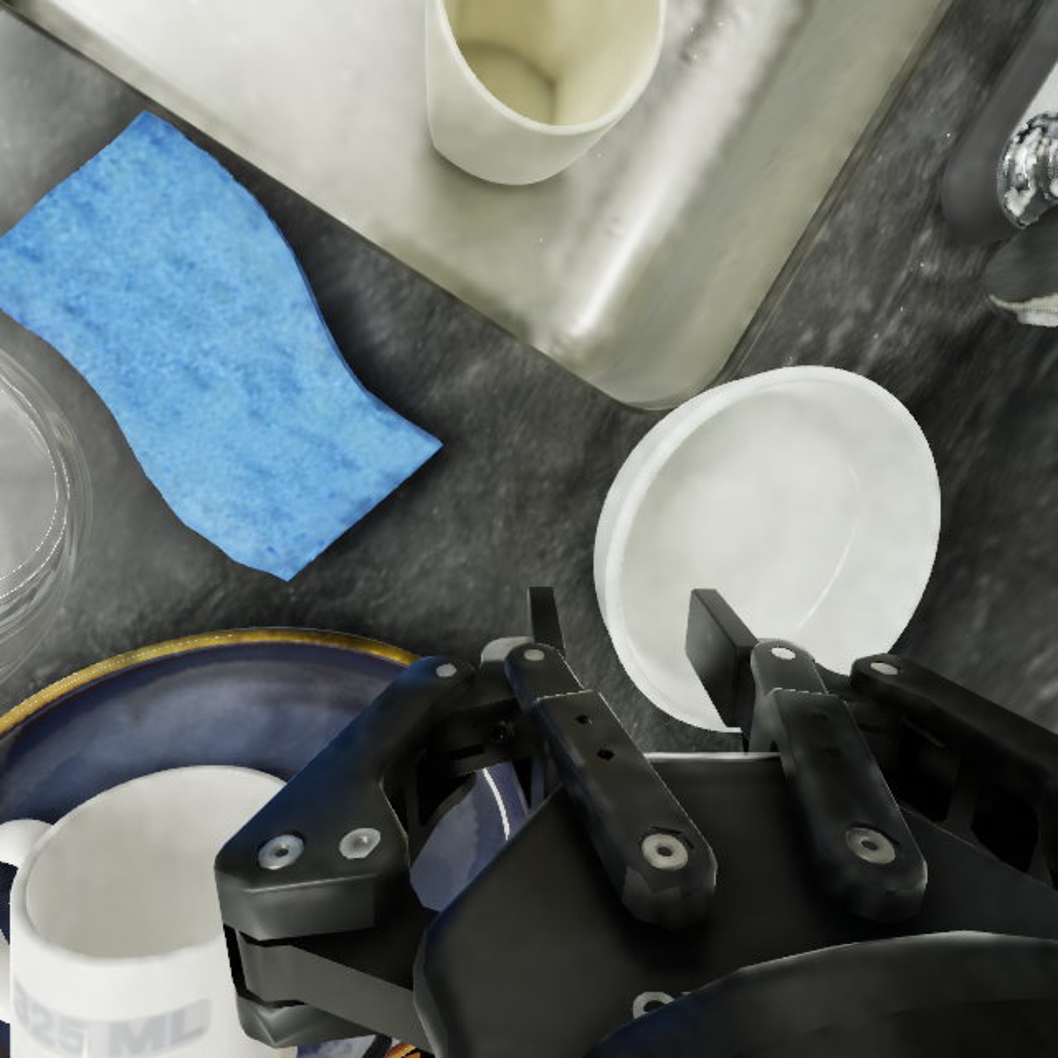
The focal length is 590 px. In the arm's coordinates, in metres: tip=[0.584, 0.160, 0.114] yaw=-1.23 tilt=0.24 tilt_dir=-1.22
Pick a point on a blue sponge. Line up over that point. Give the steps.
Blue sponge: pixel (138, 253)
Going straight down, the gripper lands at: (544, 543)
Gap right in the image ≈ -0.124 m
Gap up in the image ≈ 0.098 m
Image right, in the arm's axes = (cos(yaw), sin(yaw)) = (cos(-1.23), sin(-1.23)) = (0.334, -0.942)
Image up, in the arm's axes = (-sin(yaw), cos(yaw)) = (0.942, 0.334)
Move = gap right × image right + gap up × image up = -0.124 × (0.334, -0.942) + 0.098 × (0.942, 0.334) = (0.051, 0.150) m
New position = tip + move = (0.584, 0.160) + (0.051, 0.150) = (0.635, 0.310) m
Distance to move = √(0.051² + 0.150²) = 0.158 m
Already lined up (within 0.02 m)? 0.158 ≥ 0.02, so no
